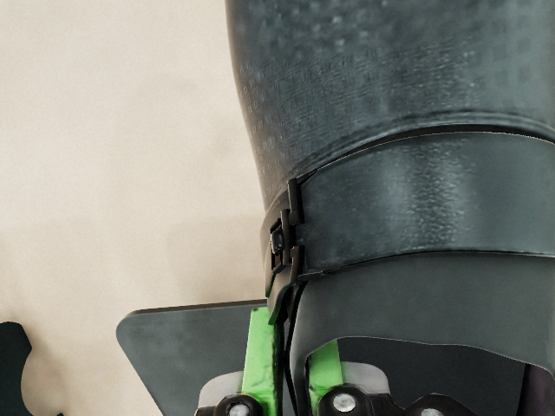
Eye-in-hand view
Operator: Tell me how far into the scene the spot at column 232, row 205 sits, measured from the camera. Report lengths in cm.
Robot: Approximately 37.7 cm
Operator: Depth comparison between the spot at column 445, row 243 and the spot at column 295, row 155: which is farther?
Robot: The spot at column 295, row 155
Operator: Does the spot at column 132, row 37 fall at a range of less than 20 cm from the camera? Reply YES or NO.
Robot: NO
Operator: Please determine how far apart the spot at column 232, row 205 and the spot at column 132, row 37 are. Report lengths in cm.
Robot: Approximately 14.2 cm
